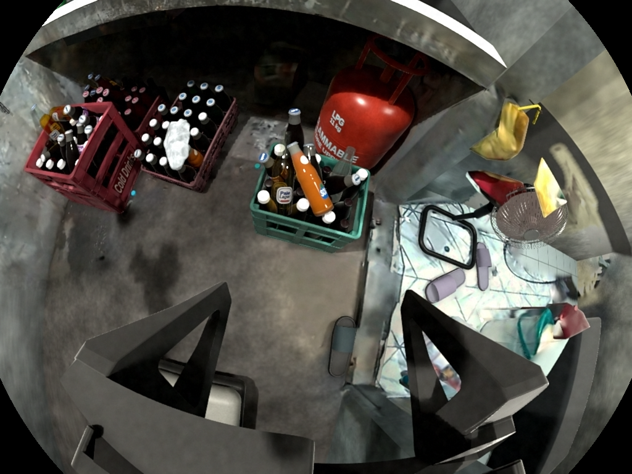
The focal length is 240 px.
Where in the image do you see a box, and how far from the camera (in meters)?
[284,78], 0.821 meters

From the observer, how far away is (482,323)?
36.52 inches

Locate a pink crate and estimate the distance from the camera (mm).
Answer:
(201,182), 798 mm

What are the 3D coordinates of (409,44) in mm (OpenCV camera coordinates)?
(177, -365, 324)

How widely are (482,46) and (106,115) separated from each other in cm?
103.2

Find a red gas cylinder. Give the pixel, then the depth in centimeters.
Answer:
(368, 105), 58.9 centimeters

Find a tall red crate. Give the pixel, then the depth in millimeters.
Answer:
(103, 199), 612 millimeters

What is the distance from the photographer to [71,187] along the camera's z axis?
0.512 m

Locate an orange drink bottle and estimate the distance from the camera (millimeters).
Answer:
(311, 182), 574 millimeters

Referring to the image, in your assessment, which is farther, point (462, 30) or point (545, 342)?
point (545, 342)

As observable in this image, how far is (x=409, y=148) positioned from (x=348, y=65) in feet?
1.993

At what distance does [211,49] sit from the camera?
88.3 cm

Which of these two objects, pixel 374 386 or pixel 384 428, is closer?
pixel 384 428

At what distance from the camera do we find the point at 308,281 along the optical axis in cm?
85.0

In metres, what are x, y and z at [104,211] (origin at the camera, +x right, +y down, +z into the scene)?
(-0.904, -0.110, 0.733)

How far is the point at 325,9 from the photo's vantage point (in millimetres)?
286

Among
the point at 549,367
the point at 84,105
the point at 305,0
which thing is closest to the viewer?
the point at 305,0

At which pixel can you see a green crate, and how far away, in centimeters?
(299, 240), 80.7 centimeters

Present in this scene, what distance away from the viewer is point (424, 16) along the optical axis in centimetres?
25.7

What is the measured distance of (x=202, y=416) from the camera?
3.05 inches

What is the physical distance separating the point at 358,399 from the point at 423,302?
79.2cm

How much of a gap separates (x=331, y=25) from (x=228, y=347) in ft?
4.422

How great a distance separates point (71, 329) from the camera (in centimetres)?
58.2
